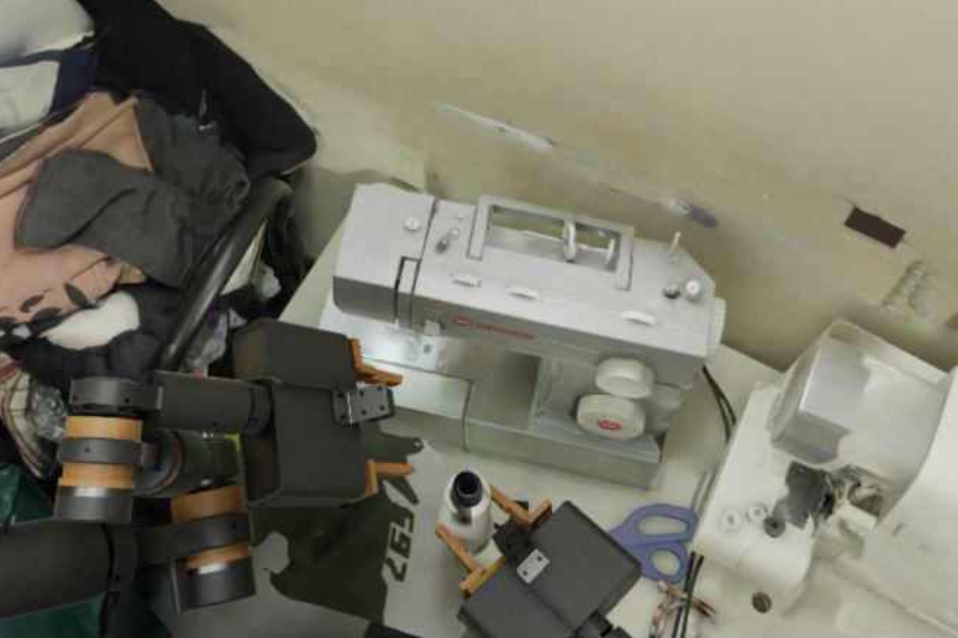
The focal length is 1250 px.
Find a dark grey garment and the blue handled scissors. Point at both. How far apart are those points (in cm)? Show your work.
Dark grey garment: pixel (108, 222), depth ≈ 145.8 cm
Blue handled scissors: pixel (641, 540), depth ≈ 137.0 cm
Gap across the image ≈ 70.5 cm
Depth gap = 145.8 - 137.0 = 8.8 cm
Total distance = √(gap across the image² + depth gap²) = √(70.5² + 8.8²) = 71.0 cm
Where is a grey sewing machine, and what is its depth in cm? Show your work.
Pixel: (573, 374)
Opposite edges: (331, 287), (700, 369)
Span in pixels = √((700 - 331)² + (369 - 287)²) = 378 px
Real span ≈ 36.7 cm
Distance = focal length × real span / span in pixels = 1250 × 36.7 / 378 = 121.4 cm
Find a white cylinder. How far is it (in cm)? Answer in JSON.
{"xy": [478, 532], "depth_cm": 113.8}
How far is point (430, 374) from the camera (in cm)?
136.5
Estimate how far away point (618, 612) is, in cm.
134.0
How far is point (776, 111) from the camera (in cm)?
114.1
